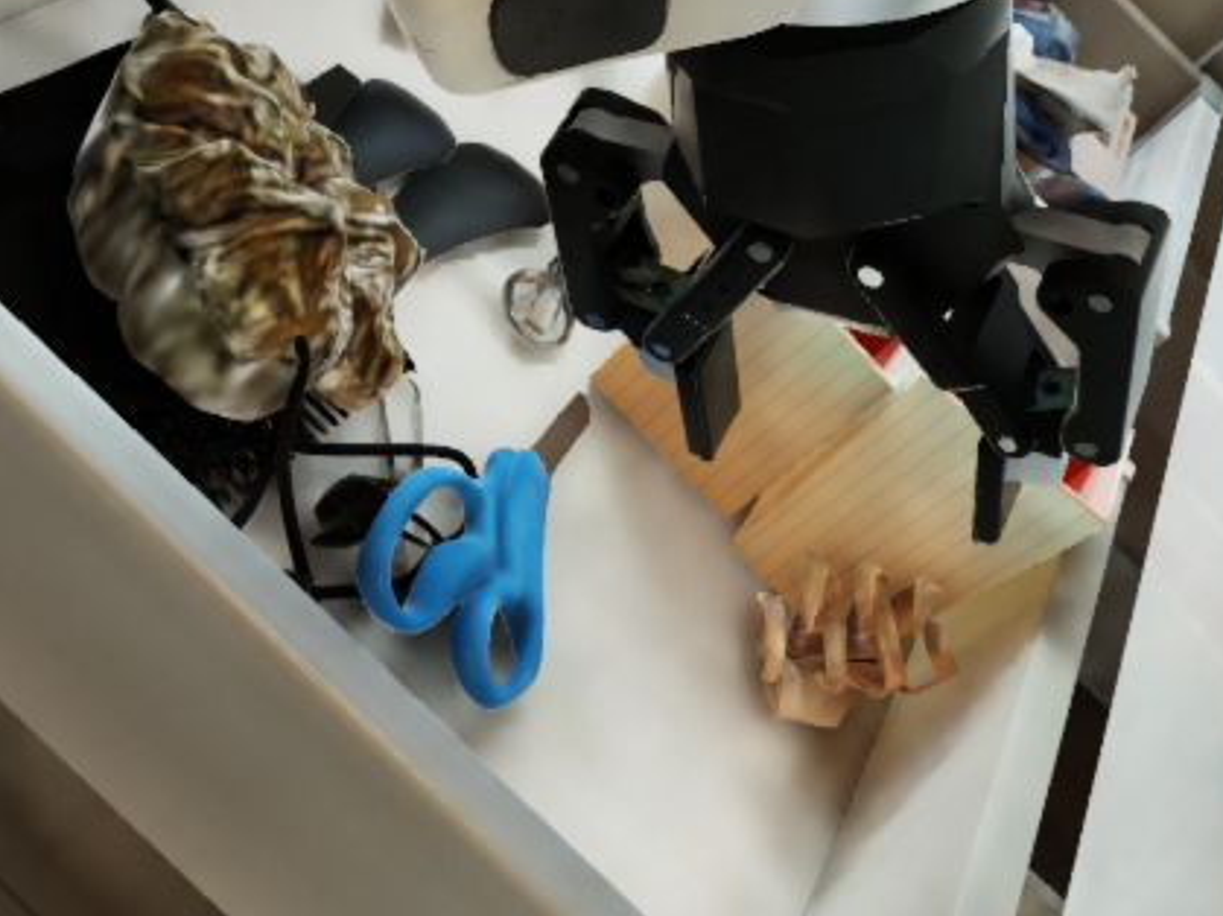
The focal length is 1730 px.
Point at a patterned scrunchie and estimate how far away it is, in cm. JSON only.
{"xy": [217, 290], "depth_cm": 39.1}
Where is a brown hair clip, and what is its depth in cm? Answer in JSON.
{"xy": [807, 687], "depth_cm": 50.7}
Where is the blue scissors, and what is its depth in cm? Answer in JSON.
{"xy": [503, 485], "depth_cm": 46.5}
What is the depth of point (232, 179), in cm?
39.5
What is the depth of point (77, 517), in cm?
32.6
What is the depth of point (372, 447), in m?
0.455
